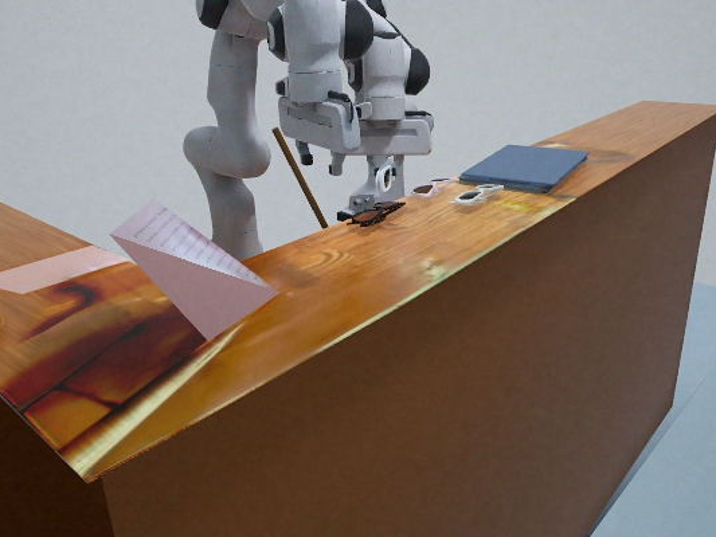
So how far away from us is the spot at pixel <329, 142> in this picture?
1.10m

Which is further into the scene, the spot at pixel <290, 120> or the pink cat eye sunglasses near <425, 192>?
the pink cat eye sunglasses near <425, 192>

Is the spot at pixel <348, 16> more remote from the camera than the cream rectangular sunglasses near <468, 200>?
no

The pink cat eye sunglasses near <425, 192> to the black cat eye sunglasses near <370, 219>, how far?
0.22m

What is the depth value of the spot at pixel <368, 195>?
2.14m

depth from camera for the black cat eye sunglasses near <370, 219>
1.40m

